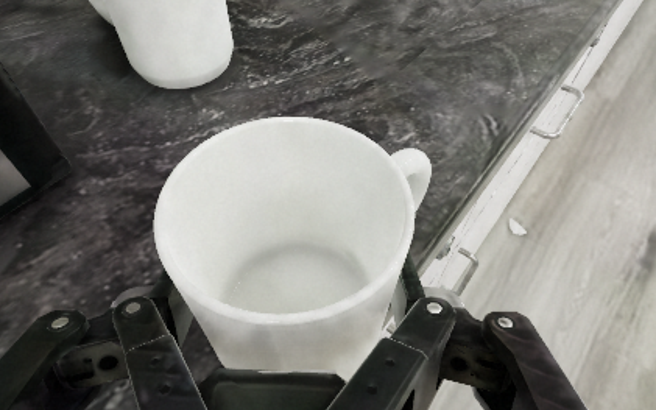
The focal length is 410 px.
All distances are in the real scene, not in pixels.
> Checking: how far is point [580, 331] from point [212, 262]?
120.8 centimetres
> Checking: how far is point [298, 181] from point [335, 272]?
5.5 centimetres
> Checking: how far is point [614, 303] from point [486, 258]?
34.8 centimetres
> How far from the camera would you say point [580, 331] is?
109.9 centimetres
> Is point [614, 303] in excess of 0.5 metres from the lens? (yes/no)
Yes
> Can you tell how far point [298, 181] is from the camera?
17.4 centimetres
